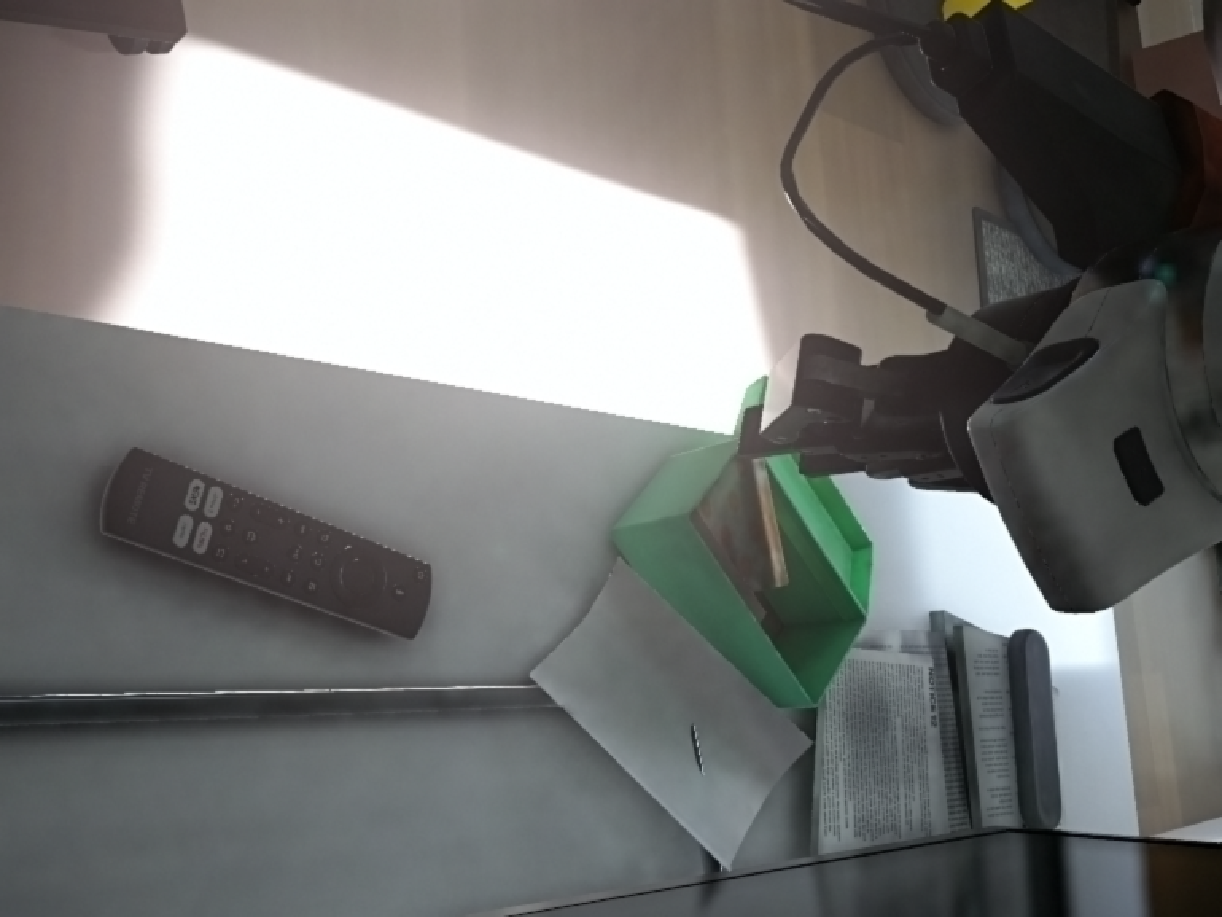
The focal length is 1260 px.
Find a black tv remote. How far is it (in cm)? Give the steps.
Location: (314, 573)
Endpoints: (106, 485), (429, 601)
Span in the image = √((429 − 106)² + (601 − 485)²) = 343 px
Physical span ≈ 15.7 cm
Depth = focal length × physical span / span in the image = 1260 × 15.7 / 343 = 57.7 cm
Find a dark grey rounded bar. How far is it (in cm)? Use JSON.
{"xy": [1044, 787], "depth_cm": 87.8}
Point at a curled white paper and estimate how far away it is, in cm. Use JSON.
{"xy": [622, 682], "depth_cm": 67.9}
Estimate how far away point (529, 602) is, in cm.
66.2
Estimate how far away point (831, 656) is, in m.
0.735
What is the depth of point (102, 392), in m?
0.529
